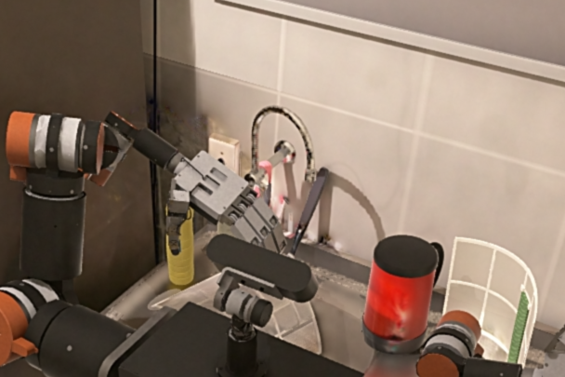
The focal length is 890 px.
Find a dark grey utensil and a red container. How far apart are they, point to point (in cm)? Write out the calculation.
Dark grey utensil: pixel (307, 212), depth ≈ 196.9 cm
Red container: pixel (395, 333), depth ≈ 179.0 cm
Difference in the image plane ≈ 30.6 cm
Depth difference = 196.9 - 179.0 = 17.9 cm
Total distance = sqrt(difference in the image plane^2 + depth difference^2) = sqrt(30.6^2 + 17.9^2) = 35.5 cm
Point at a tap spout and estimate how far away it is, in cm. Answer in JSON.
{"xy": [309, 170], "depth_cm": 174.3}
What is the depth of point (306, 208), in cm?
197.0
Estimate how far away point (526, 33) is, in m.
1.556
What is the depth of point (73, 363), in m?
1.408
